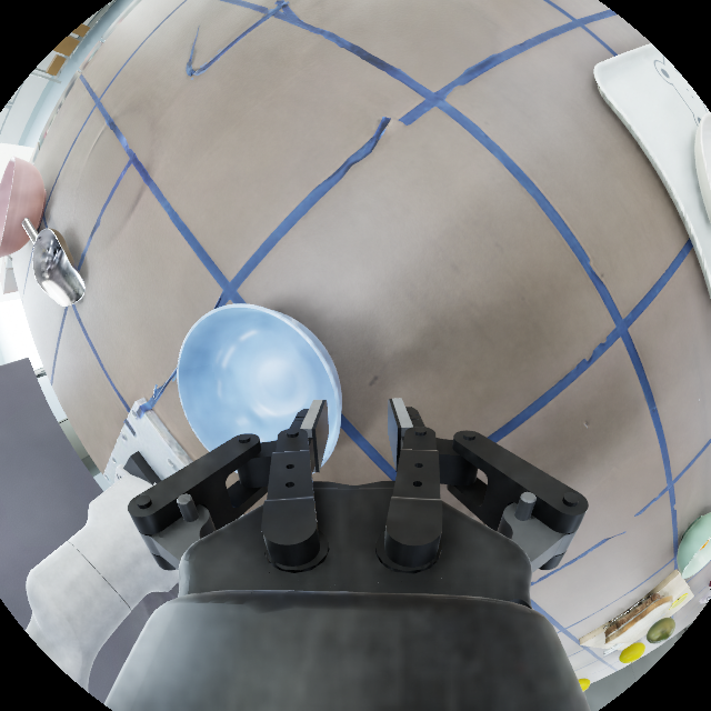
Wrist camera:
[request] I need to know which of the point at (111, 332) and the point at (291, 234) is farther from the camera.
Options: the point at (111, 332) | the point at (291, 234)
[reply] the point at (111, 332)
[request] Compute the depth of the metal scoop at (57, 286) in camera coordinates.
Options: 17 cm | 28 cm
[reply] 28 cm
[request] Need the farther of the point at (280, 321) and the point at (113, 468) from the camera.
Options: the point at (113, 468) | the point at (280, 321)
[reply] the point at (113, 468)
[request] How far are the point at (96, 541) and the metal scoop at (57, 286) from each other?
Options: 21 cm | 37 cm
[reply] 37 cm
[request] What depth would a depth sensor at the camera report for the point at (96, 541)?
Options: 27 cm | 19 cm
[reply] 19 cm
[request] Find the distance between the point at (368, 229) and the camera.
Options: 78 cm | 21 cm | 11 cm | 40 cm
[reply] 21 cm
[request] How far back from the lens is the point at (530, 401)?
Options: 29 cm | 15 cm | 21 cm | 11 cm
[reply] 21 cm
